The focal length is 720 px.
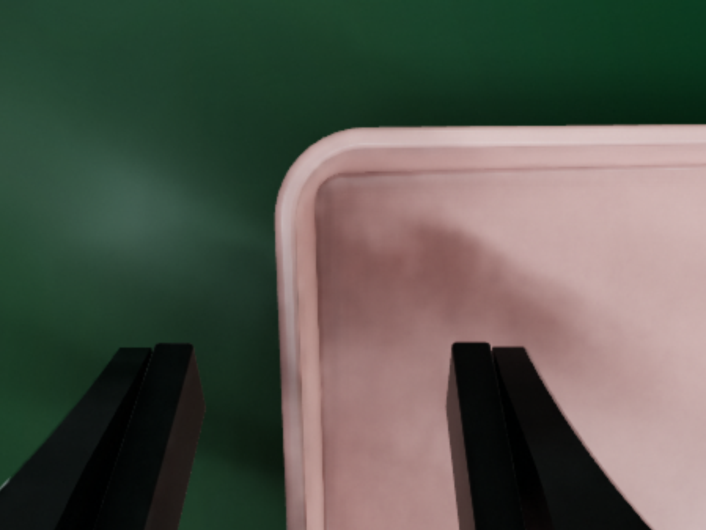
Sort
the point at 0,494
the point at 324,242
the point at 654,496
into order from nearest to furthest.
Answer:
the point at 0,494
the point at 324,242
the point at 654,496

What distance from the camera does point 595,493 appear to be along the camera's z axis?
104mm

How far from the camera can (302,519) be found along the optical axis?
0.417 ft

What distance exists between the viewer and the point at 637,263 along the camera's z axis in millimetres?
227

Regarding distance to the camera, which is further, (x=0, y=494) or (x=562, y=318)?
(x=562, y=318)

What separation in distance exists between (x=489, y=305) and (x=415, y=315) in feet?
0.077

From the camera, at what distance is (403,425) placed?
228mm

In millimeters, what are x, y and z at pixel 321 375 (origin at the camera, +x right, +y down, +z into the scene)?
(-10, 34, 222)

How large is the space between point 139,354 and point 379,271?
0.098 meters

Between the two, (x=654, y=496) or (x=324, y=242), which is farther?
(x=654, y=496)

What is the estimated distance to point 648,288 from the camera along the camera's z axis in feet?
0.749

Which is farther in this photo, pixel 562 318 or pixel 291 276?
pixel 562 318

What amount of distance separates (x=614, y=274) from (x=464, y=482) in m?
0.129

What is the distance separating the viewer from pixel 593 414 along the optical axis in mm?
233

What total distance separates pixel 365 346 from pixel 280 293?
0.105 m

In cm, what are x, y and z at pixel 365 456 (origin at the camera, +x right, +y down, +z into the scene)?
(0.4, 6.1, 22.8)

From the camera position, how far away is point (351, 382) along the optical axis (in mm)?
224

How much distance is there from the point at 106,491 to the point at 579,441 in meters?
0.074

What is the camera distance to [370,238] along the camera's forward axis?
217mm

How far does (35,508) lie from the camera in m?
0.103

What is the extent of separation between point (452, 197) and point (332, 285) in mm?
45

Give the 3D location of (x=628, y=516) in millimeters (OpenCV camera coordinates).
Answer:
(38, 35, 100)

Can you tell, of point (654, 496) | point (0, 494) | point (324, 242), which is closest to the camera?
point (0, 494)
